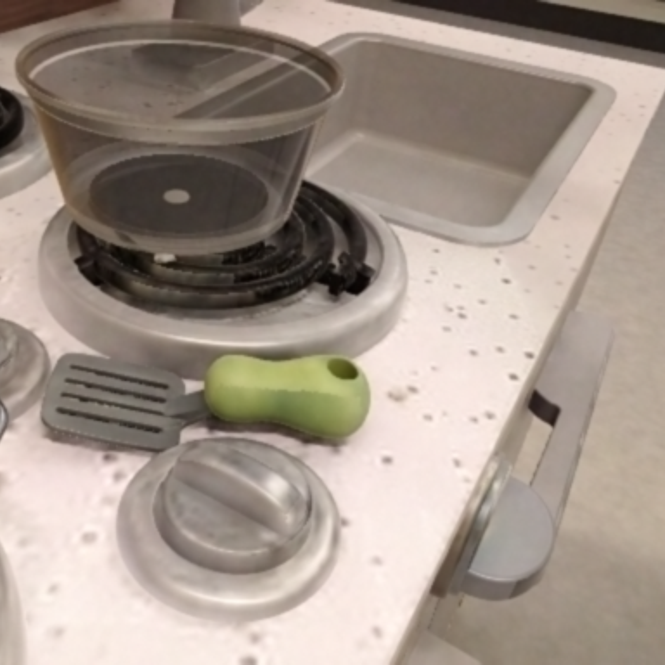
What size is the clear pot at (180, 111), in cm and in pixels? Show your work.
Actual size ~ 8.7 cm
Edges: (43, 136), (318, 136)
Apparent size = 318 - 43 = 275 px
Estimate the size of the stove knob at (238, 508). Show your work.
Actual size ~ 3.6 cm
Edges: (159, 508), (313, 508)
Apparent size = 313 - 159 = 154 px
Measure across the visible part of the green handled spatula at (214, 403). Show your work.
Actual size ~ 8.8 cm
Edges: (43, 402), (370, 405)
Apparent size = sqrt((370 - 43)**2 + (405 - 402)**2) = 327 px
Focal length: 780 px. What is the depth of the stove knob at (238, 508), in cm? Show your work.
Distance from the camera = focal length * actual size / apparent size = 780 * 3.6 / 154 = 18.2 cm
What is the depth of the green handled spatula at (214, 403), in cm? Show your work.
Distance from the camera = focal length * actual size / apparent size = 780 * 8.8 / 327 = 21.0 cm
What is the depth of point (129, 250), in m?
0.257
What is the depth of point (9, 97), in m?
0.365
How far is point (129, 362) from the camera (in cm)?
23.1
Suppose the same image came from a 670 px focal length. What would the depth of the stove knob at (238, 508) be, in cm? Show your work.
Distance from the camera = focal length * actual size / apparent size = 670 * 3.6 / 154 = 15.7 cm
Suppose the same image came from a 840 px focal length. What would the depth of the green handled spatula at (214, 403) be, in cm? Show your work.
Distance from the camera = focal length * actual size / apparent size = 840 * 8.8 / 327 = 22.6 cm
